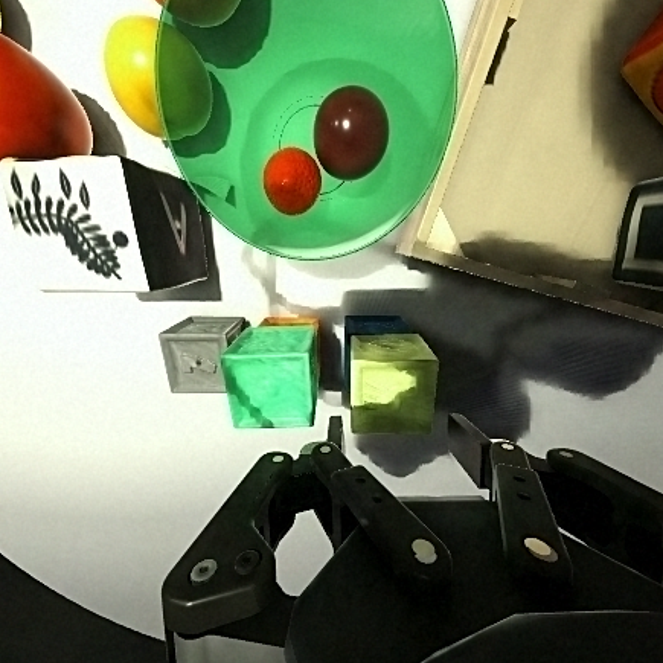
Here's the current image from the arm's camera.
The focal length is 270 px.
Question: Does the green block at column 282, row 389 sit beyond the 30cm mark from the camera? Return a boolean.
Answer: False

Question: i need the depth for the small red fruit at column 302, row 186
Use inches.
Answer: 7.5in.

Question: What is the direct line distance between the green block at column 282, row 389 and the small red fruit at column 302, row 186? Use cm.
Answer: 13.8cm.

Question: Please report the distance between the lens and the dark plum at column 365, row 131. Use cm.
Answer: 17.2cm.

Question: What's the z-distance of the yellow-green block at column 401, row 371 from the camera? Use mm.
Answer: 169mm.

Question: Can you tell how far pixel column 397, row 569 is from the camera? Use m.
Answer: 0.059m.

